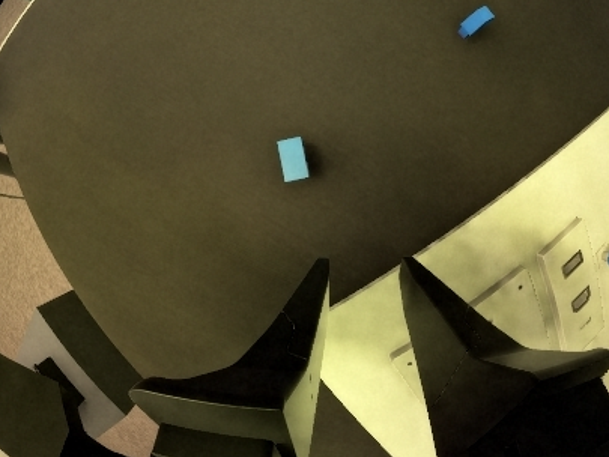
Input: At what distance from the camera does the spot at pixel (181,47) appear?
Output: 0.166 meters
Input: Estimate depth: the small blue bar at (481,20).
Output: 0.128 meters
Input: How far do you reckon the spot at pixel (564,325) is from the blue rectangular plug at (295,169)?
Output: 0.231 meters
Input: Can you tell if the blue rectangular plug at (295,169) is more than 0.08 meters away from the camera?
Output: yes
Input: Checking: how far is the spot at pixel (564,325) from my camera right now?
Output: 0.162 meters
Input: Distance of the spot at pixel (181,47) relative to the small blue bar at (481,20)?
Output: 0.194 meters
